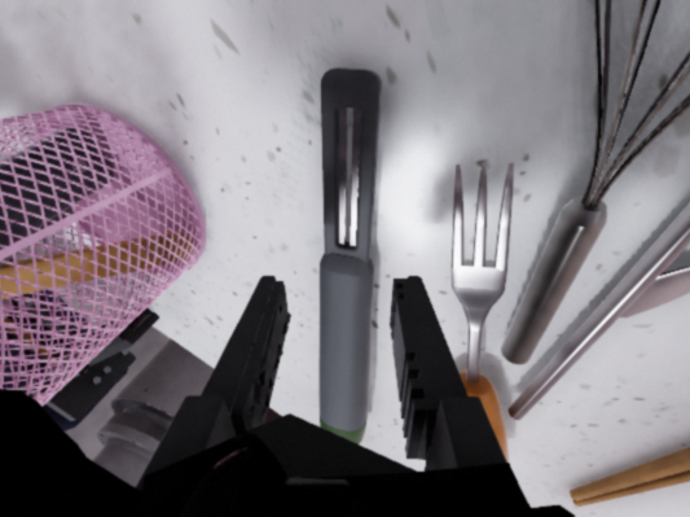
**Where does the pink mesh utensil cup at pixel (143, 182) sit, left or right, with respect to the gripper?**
left

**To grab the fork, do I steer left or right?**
right

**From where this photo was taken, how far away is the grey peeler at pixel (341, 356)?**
approx. 136 millimetres

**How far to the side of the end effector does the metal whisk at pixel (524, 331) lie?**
right: 59 millimetres

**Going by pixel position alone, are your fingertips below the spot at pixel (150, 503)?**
no

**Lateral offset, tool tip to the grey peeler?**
left: 2 millimetres

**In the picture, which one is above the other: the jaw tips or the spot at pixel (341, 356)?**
the jaw tips

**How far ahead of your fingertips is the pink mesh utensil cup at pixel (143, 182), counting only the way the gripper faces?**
approx. 38 millimetres

